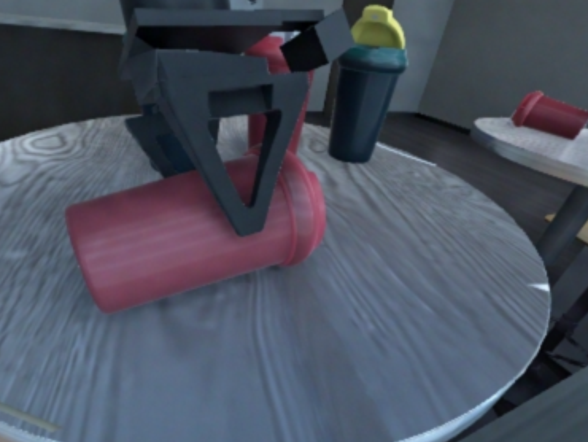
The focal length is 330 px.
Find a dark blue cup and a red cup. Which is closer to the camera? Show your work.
Dark blue cup: pixel (383, 69), depth ~ 37.5 cm
Red cup: pixel (537, 115), depth ~ 78.6 cm
Compare the depths: 37.5 < 78.6
Answer: dark blue cup
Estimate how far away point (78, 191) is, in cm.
31.3
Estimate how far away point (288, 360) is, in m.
0.179
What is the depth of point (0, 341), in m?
0.172
